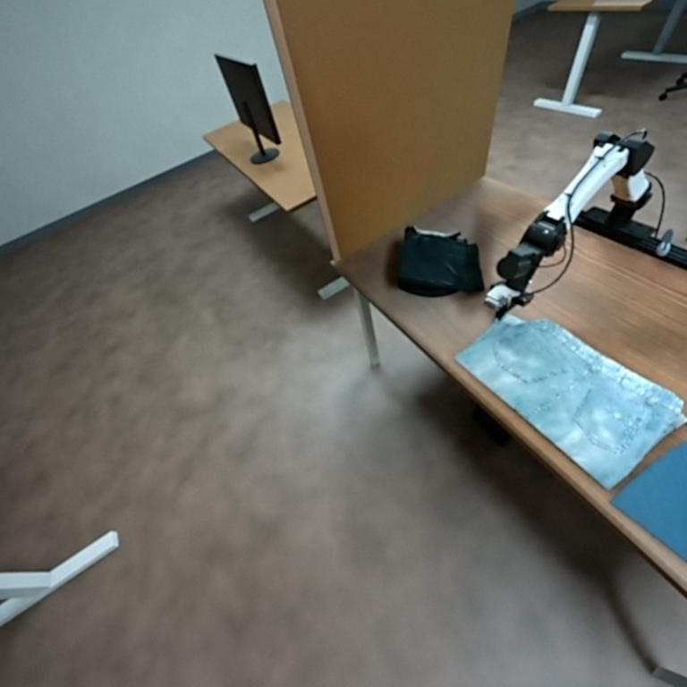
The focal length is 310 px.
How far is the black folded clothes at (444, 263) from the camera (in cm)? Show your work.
Real size ≈ 29.0 cm
Endpoints: (396, 258), (481, 268)
Size in the image = √((481 − 396)² + (268 − 258)²) = 86 px
Distance from the camera = focal length × real size ÷ size in the image = 310 × 29.0 ÷ 86 = 104.5 cm
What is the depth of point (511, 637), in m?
1.06
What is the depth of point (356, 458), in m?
1.51
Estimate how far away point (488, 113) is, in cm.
117.8
